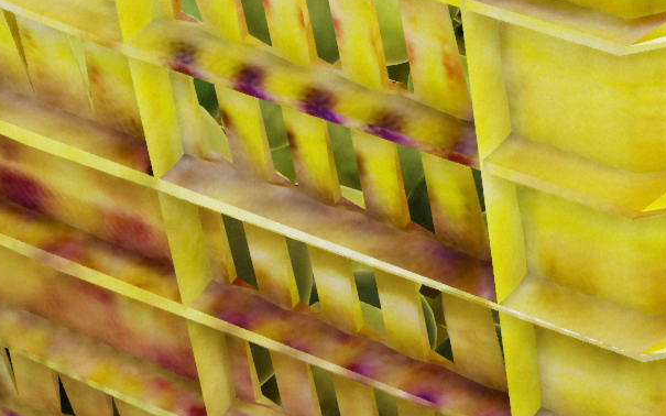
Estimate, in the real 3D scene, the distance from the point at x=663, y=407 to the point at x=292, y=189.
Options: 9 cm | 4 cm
9 cm
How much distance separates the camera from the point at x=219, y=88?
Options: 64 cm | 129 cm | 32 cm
64 cm
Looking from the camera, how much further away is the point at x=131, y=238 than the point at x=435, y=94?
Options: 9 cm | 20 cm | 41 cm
9 cm
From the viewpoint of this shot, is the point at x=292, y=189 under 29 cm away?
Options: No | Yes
No
